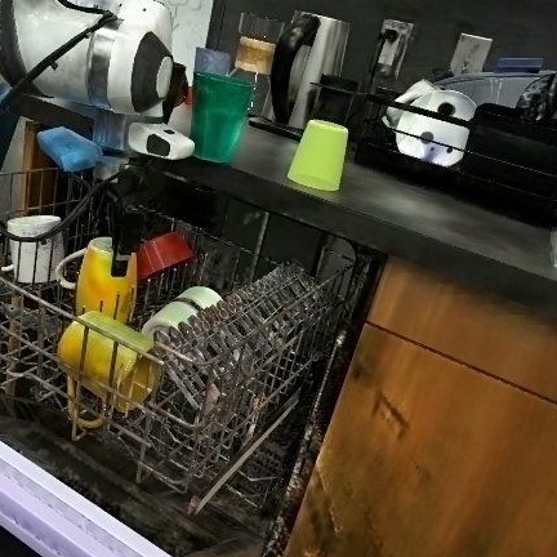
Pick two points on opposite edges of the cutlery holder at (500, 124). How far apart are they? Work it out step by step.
True span ≈ 6.5 cm
Edges: (519, 166), (531, 123)
Span in the image = √((531 − 519)² + (166 − 123)²) = 45 px
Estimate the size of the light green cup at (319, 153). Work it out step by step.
True span ≈ 9.5 cm
Edges: (311, 187), (328, 121)
Span in the image = √((328 − 311)² + (187 − 121)²) = 68 px
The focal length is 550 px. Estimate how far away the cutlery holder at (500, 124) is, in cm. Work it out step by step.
Depth = focal length × true span / span in the image = 550 × 6.5 / 45 = 79.4 cm
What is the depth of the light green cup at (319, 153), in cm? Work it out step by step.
Depth = focal length × true span / span in the image = 550 × 9.5 / 68 = 76.8 cm
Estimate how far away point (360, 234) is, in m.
0.715
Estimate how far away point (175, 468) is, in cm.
119.3
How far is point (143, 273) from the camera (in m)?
0.838
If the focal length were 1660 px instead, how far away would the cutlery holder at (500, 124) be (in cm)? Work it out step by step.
Depth = focal length × true span / span in the image = 1660 × 6.5 / 45 = 239.8 cm
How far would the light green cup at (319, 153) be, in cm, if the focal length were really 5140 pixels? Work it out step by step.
Depth = focal length × true span / span in the image = 5140 × 9.5 / 68 = 718.1 cm
